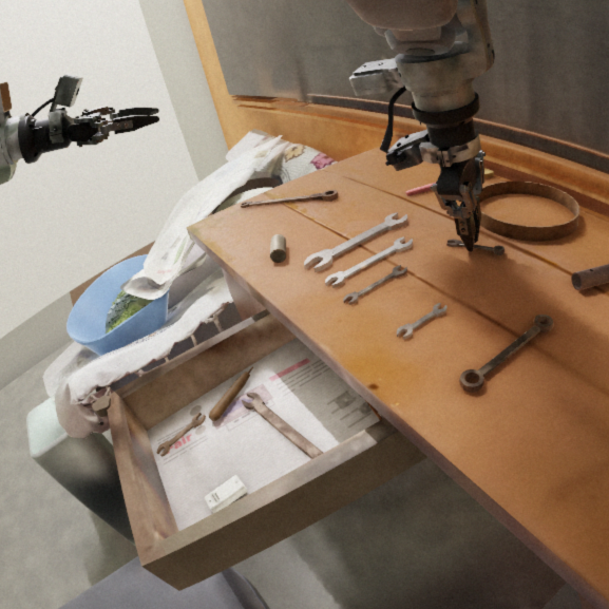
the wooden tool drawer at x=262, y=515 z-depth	39.2 cm
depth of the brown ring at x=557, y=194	59.7 cm
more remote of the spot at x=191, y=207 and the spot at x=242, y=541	The spot at x=191, y=207
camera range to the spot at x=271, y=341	64.0 cm
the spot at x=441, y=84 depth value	36.7 cm
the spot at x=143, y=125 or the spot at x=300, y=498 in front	The spot at x=300, y=498
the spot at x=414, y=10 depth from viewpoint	24.6 cm
